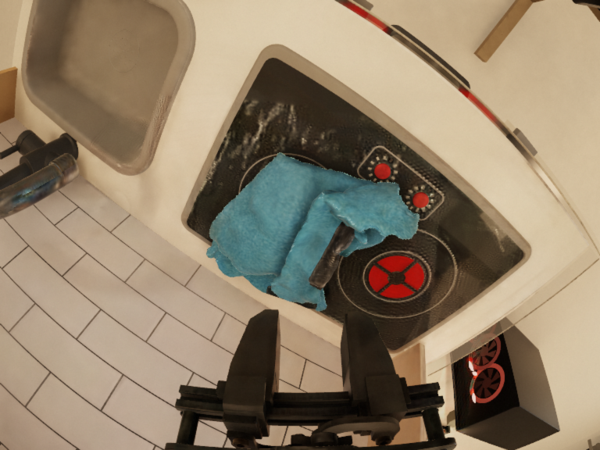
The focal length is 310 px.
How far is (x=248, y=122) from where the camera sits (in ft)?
0.729

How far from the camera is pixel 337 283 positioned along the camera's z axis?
28.5cm

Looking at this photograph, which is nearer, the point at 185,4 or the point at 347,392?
the point at 347,392

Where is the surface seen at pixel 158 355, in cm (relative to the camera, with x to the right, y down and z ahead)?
(-12.1, 11.1, 23.0)

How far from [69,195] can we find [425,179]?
0.352 metres

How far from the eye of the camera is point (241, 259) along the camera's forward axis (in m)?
0.255

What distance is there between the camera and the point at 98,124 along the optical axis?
28.3 cm

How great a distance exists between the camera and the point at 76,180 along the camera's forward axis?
292 mm

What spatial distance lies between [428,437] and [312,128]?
0.197 m

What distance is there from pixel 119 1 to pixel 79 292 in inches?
12.08

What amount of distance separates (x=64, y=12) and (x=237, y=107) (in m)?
0.288

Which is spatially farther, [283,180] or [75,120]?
[75,120]

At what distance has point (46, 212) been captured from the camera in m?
0.245

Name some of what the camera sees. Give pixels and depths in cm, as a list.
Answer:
- blue fabric (301, 210): 21.7 cm

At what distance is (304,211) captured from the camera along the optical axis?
0.715 ft

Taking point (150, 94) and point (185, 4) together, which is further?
point (150, 94)

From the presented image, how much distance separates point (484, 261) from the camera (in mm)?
235

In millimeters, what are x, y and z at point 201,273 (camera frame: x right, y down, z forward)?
(-105, 52, 314)
